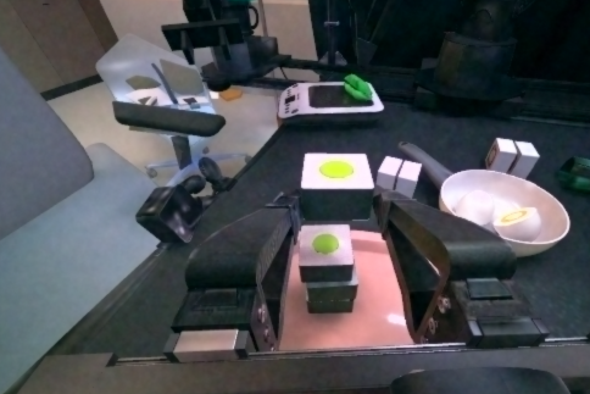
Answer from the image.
Sideways move to line up with the white sushi slice at pixel [500, 157], please. Answer in a sentence.
Compared with the fingertips, the white sushi slice at pixel [500, 157] sits off to the side by 0.226 m right.
How far should I advance the hand so its fingertips are level with the white sushi slice at pixel [500, 157]? Answer in a sentence.
Along the gripper's pointing direction, the white sushi slice at pixel [500, 157] lies ahead of the fingertips by 0.177 m.
how much distance between gripper fingers and the white appliance at pixel [324, 106]
Answer in a sentence.
Right now, the white appliance at pixel [324, 106] is 0.341 m from the gripper tips.
